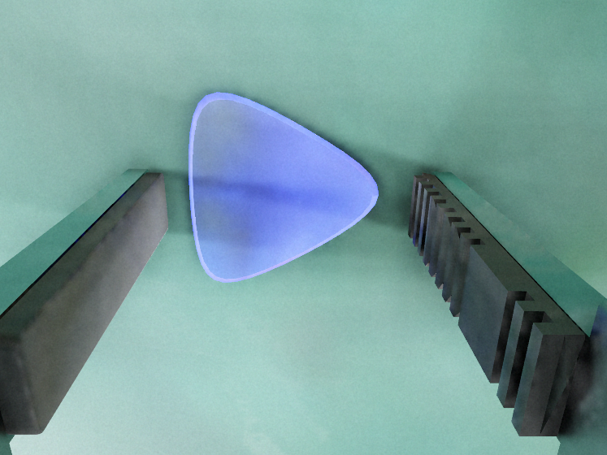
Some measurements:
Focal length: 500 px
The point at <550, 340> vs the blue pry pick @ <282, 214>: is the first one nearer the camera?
yes
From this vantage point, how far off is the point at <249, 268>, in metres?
Around 0.100 m.
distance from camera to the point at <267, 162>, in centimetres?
It's about 9.2 cm away.
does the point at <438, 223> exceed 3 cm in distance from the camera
yes
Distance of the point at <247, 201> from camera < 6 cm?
no
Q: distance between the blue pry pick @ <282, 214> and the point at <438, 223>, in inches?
About 1.2 in apart.
